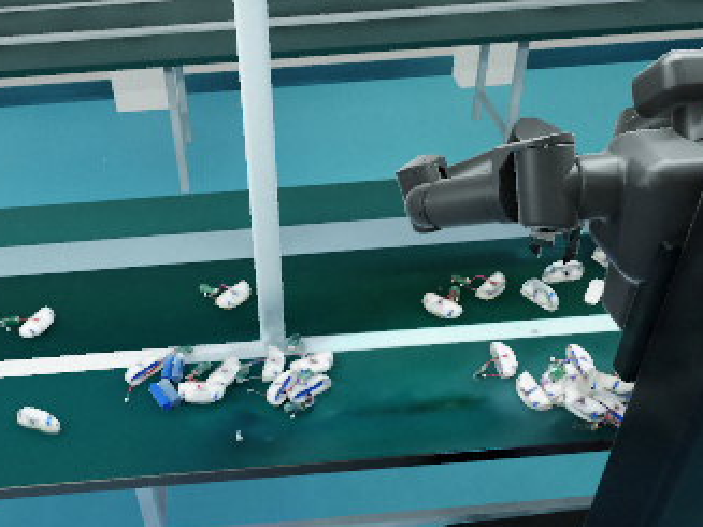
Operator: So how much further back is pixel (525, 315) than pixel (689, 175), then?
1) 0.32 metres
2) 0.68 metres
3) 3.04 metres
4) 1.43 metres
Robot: 2
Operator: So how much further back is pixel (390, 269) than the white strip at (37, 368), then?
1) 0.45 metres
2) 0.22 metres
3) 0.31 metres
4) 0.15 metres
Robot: 3
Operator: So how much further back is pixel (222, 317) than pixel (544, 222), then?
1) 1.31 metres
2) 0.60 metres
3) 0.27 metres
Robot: 2
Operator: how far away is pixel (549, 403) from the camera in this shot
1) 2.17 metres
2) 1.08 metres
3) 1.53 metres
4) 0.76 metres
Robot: 3
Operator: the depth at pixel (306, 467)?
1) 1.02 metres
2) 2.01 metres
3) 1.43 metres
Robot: 3
